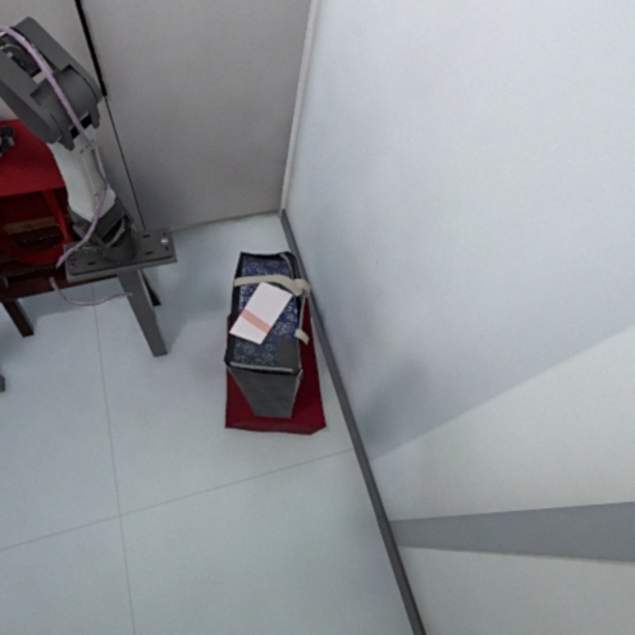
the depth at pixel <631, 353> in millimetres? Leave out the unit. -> 485
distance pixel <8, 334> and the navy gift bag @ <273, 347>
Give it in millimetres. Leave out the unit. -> 888
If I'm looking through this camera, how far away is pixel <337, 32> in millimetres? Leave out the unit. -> 946
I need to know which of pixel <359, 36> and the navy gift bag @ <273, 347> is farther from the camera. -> navy gift bag @ <273, 347>
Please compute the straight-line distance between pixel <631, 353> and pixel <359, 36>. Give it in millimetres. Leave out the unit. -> 701
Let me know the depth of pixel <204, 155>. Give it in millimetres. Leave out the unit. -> 1315
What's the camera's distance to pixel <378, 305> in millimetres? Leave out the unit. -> 1059
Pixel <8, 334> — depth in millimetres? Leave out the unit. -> 1419
